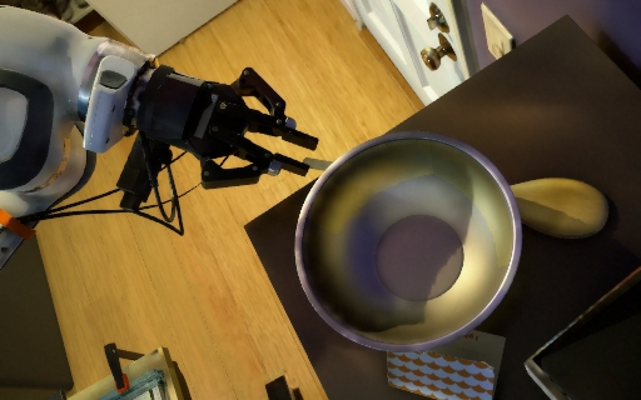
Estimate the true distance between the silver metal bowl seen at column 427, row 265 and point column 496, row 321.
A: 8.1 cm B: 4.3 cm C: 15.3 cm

A

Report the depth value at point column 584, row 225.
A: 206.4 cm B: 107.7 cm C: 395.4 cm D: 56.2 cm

D

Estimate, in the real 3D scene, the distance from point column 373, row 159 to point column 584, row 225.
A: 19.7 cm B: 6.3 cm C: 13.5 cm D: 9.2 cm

A

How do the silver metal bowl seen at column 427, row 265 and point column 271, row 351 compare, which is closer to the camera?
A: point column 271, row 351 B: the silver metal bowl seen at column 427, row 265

B

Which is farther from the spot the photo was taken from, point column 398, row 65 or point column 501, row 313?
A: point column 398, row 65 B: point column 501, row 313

A

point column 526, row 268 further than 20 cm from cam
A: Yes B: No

A

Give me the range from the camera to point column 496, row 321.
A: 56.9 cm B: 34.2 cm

A

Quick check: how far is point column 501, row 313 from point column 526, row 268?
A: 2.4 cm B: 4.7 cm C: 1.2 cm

B

